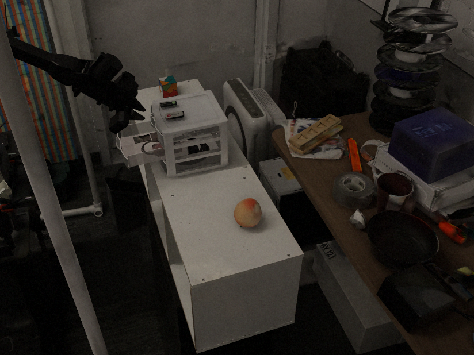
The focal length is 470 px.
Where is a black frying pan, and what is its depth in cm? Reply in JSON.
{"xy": [416, 239], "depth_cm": 128.1}
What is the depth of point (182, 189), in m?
1.391
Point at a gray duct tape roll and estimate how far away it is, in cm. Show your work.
Position in the image: (340, 195)
Edge pixels: (333, 186), (372, 194)
Size in the image = sqrt((372 - 333)^2 + (194 - 186)^2) = 40 px
True size: about 11.2 cm
Distance from the camera = focal length * true size / size in the image = 470 * 11.2 / 40 = 131.6 cm
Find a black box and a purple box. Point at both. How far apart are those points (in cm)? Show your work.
Black box: at (429, 300), depth: about 106.3 cm
Purple box: at (447, 141), depth: about 123.1 cm
Offset across the image: about 37.5 cm
Depth offset = 123.1 - 106.3 = 16.8 cm
Distance = sqrt(offset across the image^2 + depth offset^2) = sqrt(37.5^2 + 16.8^2) = 41.1 cm
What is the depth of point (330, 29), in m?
2.464
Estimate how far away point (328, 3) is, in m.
2.439
